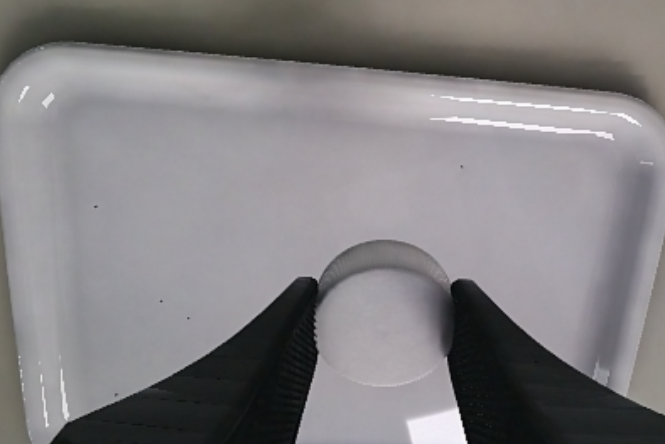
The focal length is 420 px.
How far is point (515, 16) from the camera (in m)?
0.162
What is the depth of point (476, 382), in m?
0.091
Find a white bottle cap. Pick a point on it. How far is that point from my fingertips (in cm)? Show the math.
Where the fingertips would meet: at (384, 308), depth ≈ 12.1 cm
White bottle cap: at (399, 323), depth ≈ 11.2 cm
Ahead = object depth − fingertip depth = 11.2 − 12.1 = -0.9 cm
Right of the fingertips ≈ 0.4 cm
Down from the fingertips ≈ 0.1 cm
Distance = √(ahead² + right² + down²) = √((-0.9)² + 0.4² + 0.1²) = 1.0 cm
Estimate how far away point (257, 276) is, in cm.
18.0
